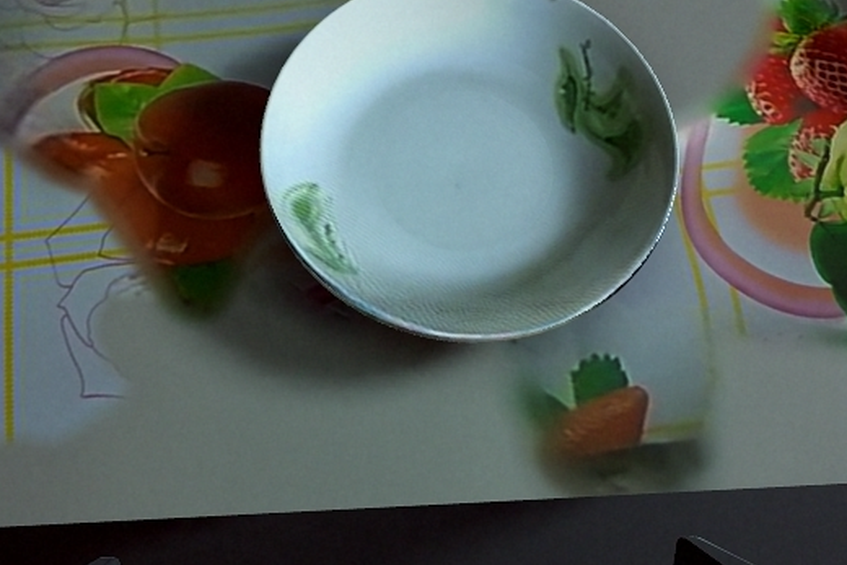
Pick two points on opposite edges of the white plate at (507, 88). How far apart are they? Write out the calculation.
Real size ≈ 16.4 cm
Edges: (260, 157), (679, 157)
Size in pixels = 679 − 260 = 419 px
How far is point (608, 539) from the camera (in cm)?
102.4
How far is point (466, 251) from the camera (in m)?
0.281
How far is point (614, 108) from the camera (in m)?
0.285
